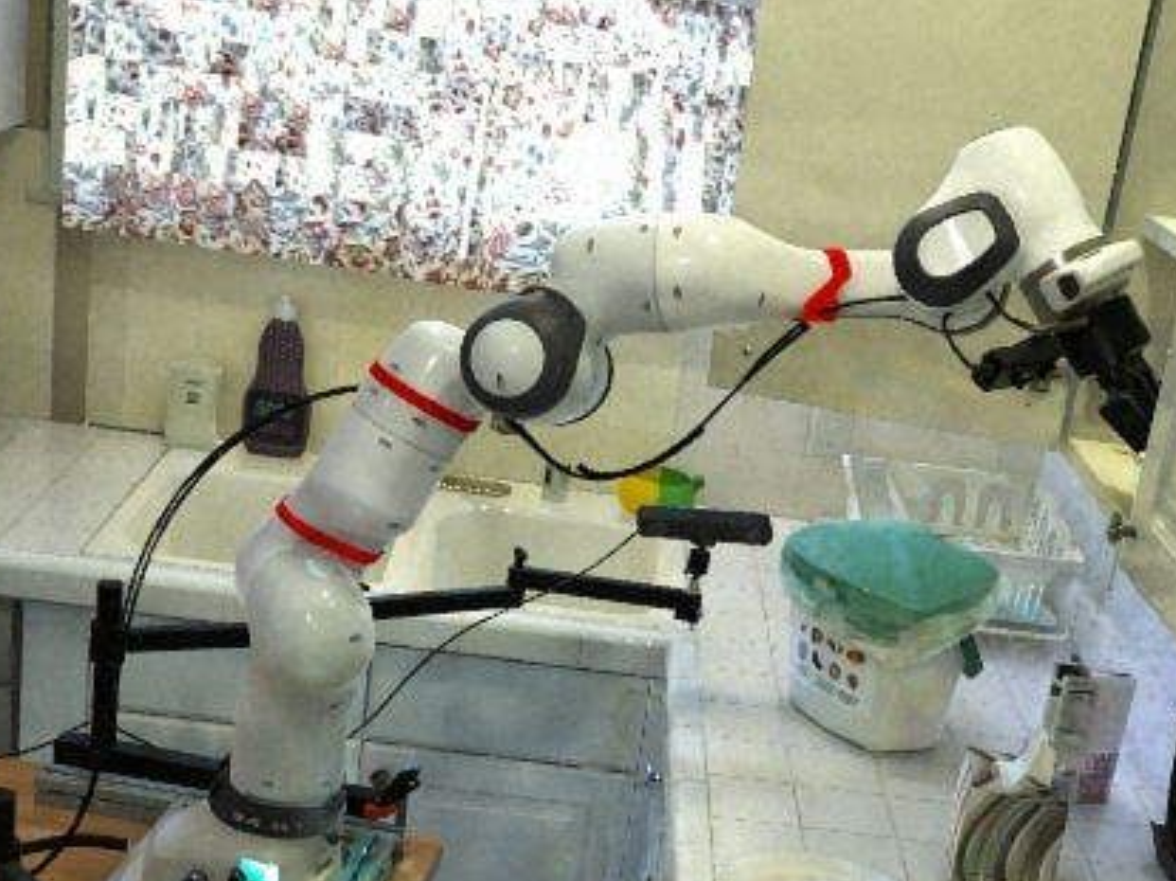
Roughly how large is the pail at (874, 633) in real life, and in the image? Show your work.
Real size ≈ 29.6 cm
Opposite edges: (841, 738), (910, 523)
Size in the image = √((910 - 841)² + (738 - 523)²) = 226 px
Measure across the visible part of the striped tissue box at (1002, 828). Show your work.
Real size ≈ 12.0 cm
Opposite edges: (951, 818), (1061, 840)
Size in the image = √((1061 - 951)² + (840 - 818)²) = 112 px
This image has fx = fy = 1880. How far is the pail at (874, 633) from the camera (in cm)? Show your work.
Depth = focal length · real size / size in the image = 1880 · 29.6 / 226 = 246.2 cm
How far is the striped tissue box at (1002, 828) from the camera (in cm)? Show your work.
Depth = focal length · real size / size in the image = 1880 · 12.0 / 112 = 201.4 cm
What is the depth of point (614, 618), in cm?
264.8
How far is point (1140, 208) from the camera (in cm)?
187.7
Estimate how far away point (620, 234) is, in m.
1.705
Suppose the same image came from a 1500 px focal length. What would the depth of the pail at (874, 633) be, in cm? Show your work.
Depth = focal length · real size / size in the image = 1500 · 29.6 / 226 = 196.5 cm
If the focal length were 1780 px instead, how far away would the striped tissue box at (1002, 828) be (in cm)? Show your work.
Depth = focal length · real size / size in the image = 1780 · 12.0 / 112 = 190.7 cm
